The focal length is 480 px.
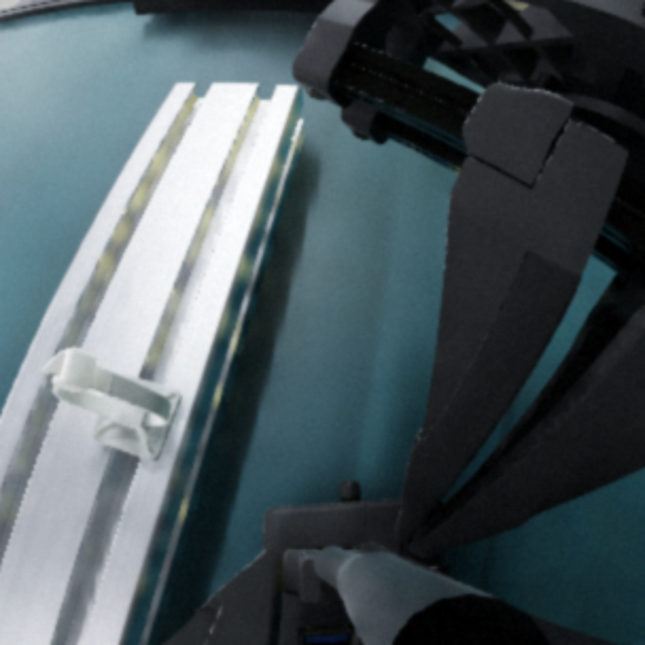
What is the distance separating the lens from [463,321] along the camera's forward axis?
3.10 inches

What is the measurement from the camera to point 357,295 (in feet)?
0.562

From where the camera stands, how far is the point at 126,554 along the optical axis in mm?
100

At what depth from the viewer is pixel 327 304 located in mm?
170

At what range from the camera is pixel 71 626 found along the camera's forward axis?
0.316 feet

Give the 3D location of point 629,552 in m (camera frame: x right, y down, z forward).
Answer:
(0.106, 0.077, 0.126)

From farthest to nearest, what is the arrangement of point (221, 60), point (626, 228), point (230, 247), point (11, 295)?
1. point (221, 60)
2. point (11, 295)
3. point (230, 247)
4. point (626, 228)

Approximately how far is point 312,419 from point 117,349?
64 mm

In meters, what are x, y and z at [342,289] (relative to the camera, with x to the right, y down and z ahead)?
(0.007, -0.012, 0.173)

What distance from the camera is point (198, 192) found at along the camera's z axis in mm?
157

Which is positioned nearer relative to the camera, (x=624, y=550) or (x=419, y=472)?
(x=419, y=472)

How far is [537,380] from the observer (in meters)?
0.156

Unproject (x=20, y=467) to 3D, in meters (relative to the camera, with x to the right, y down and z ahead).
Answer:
(-0.087, 0.045, 0.116)

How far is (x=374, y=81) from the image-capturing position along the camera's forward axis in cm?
8.6

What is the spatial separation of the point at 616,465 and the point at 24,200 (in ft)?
0.822

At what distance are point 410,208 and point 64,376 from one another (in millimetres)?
153

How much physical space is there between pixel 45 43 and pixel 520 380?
398 mm

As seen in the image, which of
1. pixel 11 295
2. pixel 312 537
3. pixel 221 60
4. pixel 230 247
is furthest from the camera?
pixel 221 60

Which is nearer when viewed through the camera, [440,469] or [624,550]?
[440,469]

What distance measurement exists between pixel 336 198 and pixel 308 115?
0.059 m

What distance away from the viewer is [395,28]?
11.0 cm

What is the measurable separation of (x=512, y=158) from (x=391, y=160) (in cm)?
14.5

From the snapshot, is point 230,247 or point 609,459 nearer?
point 609,459
